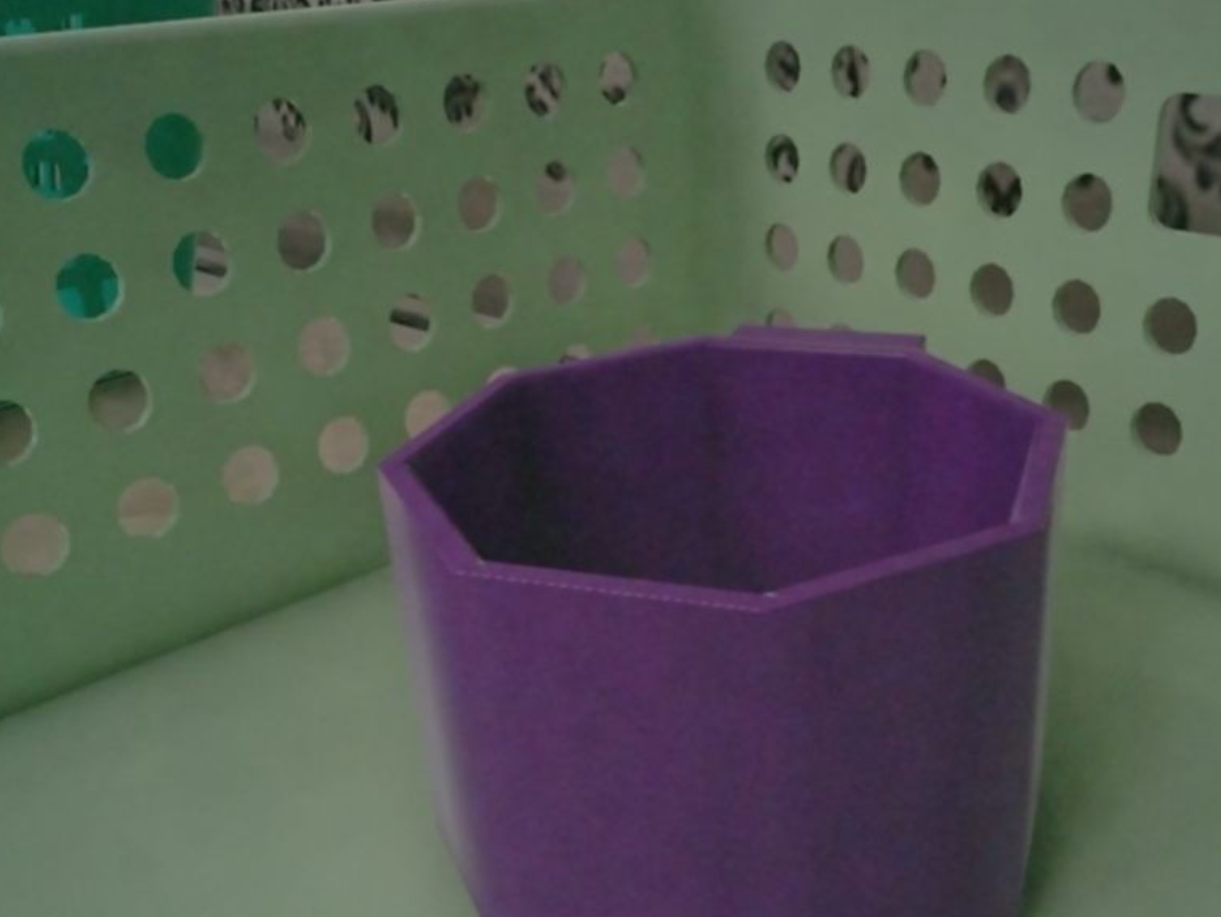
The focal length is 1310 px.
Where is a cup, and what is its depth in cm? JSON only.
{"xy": [814, 624], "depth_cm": 9.9}
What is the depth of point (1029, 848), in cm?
13.8
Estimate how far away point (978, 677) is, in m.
0.109
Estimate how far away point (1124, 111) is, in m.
0.176
